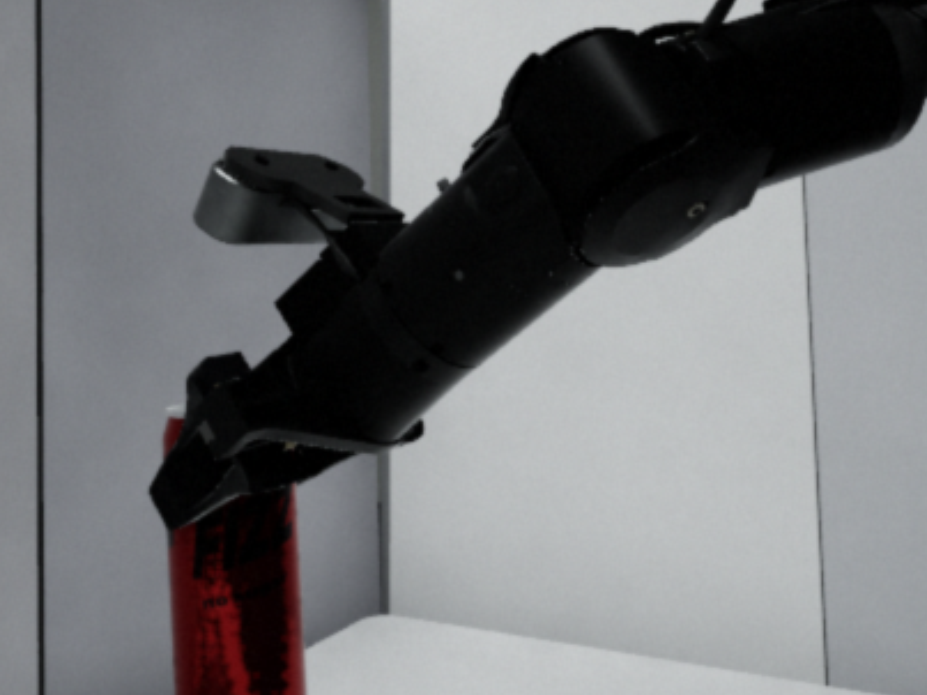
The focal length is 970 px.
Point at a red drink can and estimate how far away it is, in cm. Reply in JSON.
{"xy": [258, 659], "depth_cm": 39.9}
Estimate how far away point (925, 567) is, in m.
0.748
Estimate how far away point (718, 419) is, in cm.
82.8
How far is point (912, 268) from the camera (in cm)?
76.0
